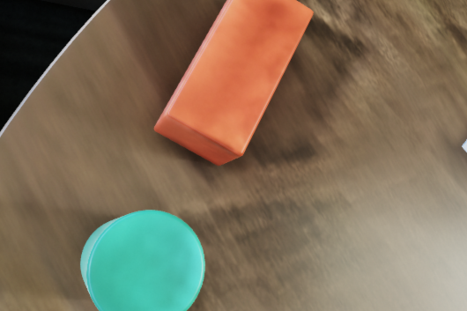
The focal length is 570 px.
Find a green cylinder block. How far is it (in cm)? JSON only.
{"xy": [137, 294], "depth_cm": 13.8}
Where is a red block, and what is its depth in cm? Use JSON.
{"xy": [217, 85], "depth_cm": 18.8}
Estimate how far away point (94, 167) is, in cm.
20.0
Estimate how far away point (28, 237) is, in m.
0.19
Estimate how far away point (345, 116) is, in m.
0.24
